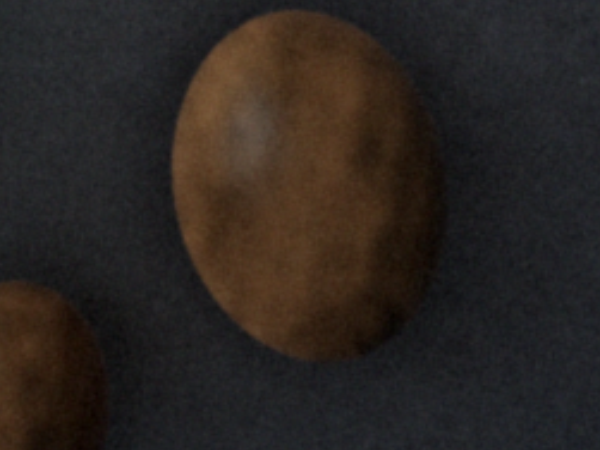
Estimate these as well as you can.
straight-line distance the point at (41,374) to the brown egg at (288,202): 5 centimeters
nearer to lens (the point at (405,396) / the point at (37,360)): The point at (37,360)
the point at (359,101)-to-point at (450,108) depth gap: 4 centimeters
